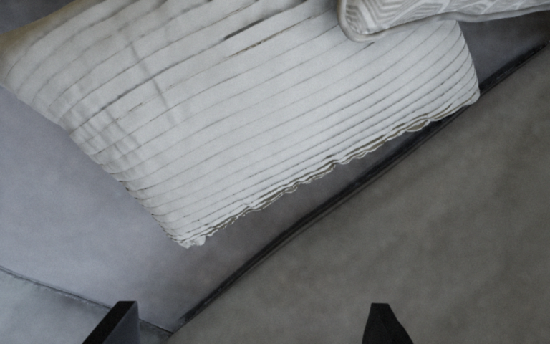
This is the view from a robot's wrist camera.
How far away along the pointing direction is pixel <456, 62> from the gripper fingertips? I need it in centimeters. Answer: Approx. 18.3 cm.
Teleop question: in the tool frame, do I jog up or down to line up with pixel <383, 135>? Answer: Move up.
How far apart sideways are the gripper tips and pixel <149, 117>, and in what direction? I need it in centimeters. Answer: Should be 9.0 cm left.
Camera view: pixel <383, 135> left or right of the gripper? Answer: Easy: right.
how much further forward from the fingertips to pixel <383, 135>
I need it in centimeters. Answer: About 19.1 cm.
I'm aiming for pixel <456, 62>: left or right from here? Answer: From what I can see, right.
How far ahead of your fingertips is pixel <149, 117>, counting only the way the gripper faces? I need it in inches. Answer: Roughly 4.6 in.
